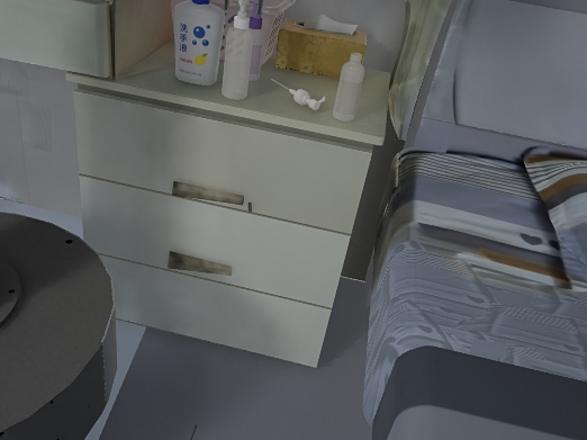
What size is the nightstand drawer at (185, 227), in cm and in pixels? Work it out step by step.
True size ≈ 54.8 cm
Endpoints: (81, 202), (342, 265)
Apparent size = √((342 − 81)² + (265 − 202)²) = 268 px
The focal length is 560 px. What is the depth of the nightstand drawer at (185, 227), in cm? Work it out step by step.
Distance from the camera = focal length × true size ÷ apparent size = 560 × 54.8 ÷ 268 = 114.5 cm
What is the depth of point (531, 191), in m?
1.100
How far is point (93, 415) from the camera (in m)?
0.841
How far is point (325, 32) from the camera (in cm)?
116.1
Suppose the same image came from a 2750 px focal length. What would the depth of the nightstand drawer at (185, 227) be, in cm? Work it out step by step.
Distance from the camera = focal length × true size ÷ apparent size = 2750 × 54.8 ÷ 268 = 562.3 cm
